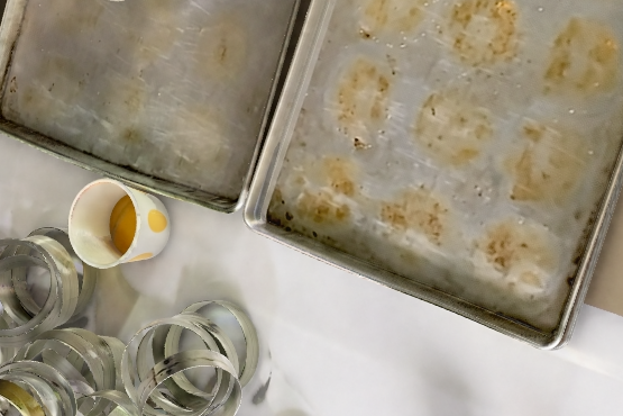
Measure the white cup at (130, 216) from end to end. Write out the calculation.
True size ~ 13.0 cm
Opposite edges: (68, 231), (166, 208)
Apparent size = sqrt((166 - 68)**2 + (231 - 208)**2) = 101 px
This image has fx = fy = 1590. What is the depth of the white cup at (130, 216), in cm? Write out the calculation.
Depth = focal length * true size / apparent size = 1590 * 13.0 / 101 = 204.7 cm
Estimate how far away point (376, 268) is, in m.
1.920
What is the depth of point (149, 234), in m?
2.059
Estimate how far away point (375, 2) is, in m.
1.955
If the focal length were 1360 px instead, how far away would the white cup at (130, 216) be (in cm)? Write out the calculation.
Depth = focal length * true size / apparent size = 1360 * 13.0 / 101 = 175.0 cm
